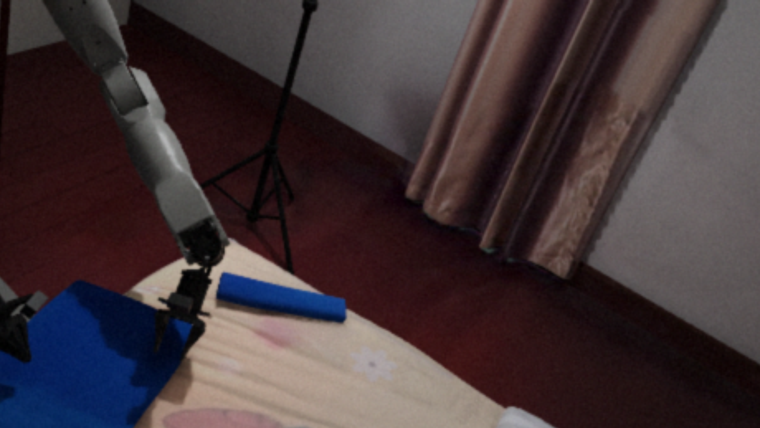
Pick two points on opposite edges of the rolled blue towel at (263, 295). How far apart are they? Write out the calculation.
True span ≈ 29.1 cm
Edges: (218, 285), (346, 314)
Span in the image = √((346 - 218)² + (314 - 285)²) = 131 px
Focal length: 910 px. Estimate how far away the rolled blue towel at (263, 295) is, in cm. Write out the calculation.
Depth = focal length × true span / span in the image = 910 × 29.1 / 131 = 202.1 cm
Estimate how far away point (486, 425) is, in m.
1.921
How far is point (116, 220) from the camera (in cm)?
294.3
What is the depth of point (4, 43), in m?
2.730
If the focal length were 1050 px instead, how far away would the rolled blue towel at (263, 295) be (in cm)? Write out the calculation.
Depth = focal length × true span / span in the image = 1050 × 29.1 / 131 = 233.2 cm
